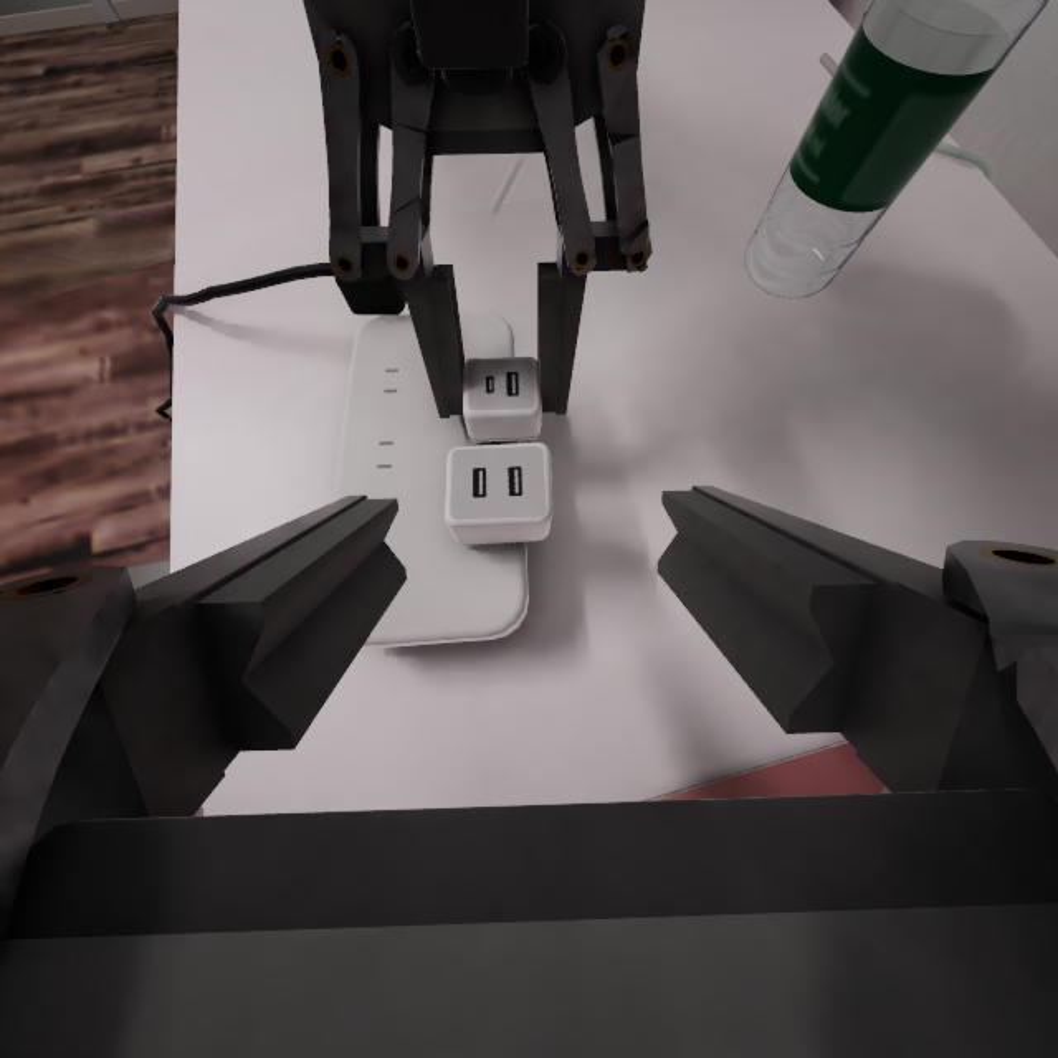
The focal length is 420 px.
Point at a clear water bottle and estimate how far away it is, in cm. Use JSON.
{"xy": [898, 104], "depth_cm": 18.5}
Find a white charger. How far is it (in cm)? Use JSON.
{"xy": [514, 501], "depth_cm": 16.3}
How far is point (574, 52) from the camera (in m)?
0.11
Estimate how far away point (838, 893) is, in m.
0.02
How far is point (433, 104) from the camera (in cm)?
12.0
